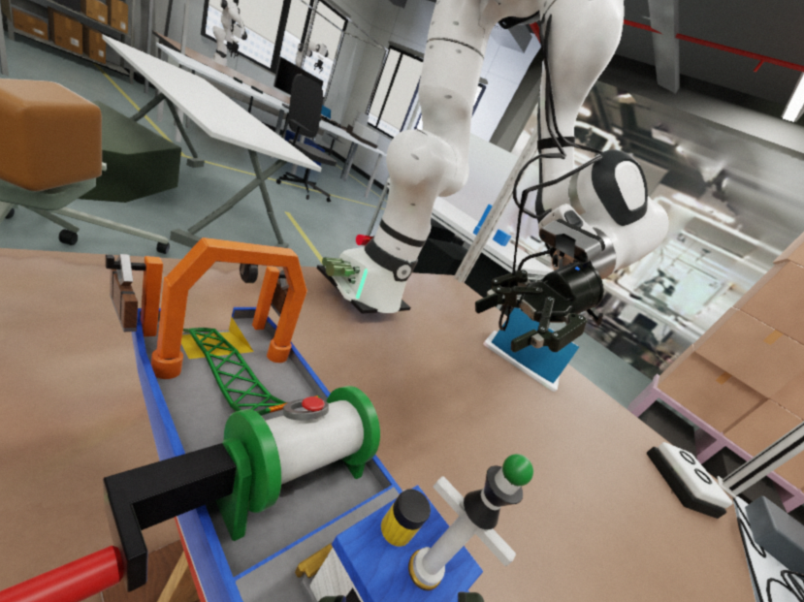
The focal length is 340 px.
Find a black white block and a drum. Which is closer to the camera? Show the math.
Black white block: pixel (686, 465), depth ≈ 87.0 cm
Drum: pixel (357, 429), depth ≈ 22.3 cm
Comparison: 22.3 < 87.0
Answer: drum
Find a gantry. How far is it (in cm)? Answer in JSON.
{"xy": [170, 322], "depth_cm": 22.5}
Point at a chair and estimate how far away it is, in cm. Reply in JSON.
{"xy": [0, 190], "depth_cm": 104.8}
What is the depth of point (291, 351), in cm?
31.9
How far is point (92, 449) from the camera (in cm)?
36.1
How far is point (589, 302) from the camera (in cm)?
48.5
